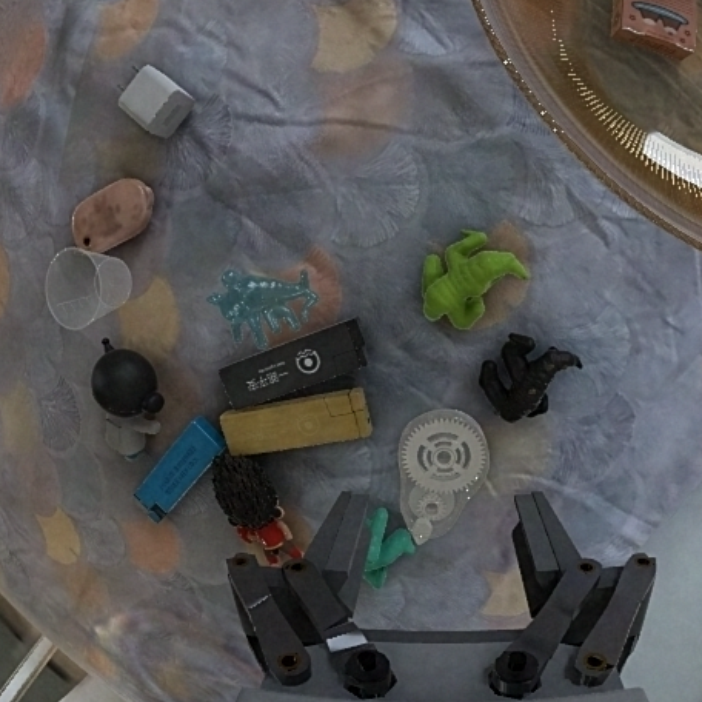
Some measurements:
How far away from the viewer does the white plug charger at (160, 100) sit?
~8.5 in
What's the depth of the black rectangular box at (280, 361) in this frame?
~9.7 in
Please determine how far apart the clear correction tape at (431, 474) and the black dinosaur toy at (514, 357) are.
~2.9 in
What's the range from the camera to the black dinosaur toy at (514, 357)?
~8.6 in
